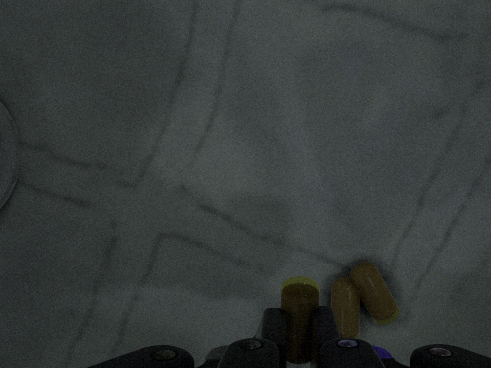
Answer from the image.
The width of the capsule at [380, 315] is 1.2 cm.
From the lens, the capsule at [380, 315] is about 17.1 cm away.
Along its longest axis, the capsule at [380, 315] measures 2.7 cm.
